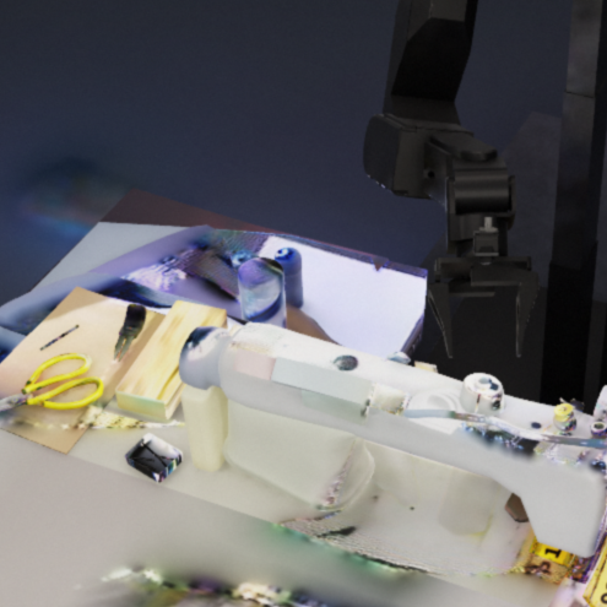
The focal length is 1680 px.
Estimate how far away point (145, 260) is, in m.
2.678
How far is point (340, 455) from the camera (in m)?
1.915
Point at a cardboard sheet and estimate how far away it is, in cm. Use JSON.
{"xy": [93, 307], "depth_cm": 226.0}
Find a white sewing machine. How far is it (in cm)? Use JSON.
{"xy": [264, 428], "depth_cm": 193.1}
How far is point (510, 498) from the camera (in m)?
1.973
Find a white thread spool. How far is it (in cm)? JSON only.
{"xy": [480, 385], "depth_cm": 177.7}
